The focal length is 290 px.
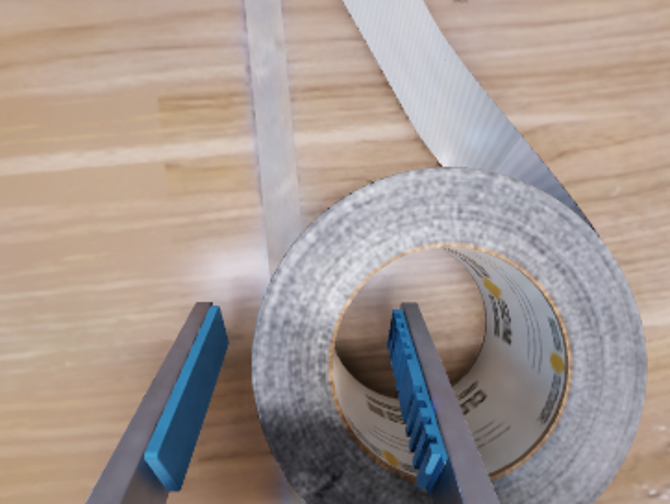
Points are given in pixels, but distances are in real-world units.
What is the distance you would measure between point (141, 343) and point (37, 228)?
77mm

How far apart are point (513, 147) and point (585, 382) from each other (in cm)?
8.7

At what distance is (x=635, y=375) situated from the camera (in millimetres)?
104

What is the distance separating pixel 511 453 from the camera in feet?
0.35

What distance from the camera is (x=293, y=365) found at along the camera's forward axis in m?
0.10

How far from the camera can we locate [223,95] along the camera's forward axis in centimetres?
13.5

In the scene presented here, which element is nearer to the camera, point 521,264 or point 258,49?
point 521,264

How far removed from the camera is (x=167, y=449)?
0.240 feet

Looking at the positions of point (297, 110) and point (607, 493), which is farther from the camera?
point (607, 493)

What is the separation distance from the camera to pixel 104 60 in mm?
131

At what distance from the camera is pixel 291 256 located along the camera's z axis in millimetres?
95

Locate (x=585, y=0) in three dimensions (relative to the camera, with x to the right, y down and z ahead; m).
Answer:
(0.126, -0.129, 0.141)

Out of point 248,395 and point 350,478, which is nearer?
point 350,478

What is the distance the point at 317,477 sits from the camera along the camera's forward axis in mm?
101

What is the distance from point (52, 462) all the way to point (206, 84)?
0.658ft

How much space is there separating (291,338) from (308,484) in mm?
47

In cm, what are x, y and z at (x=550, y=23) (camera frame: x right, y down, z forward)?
(10.8, -11.7, 14.1)
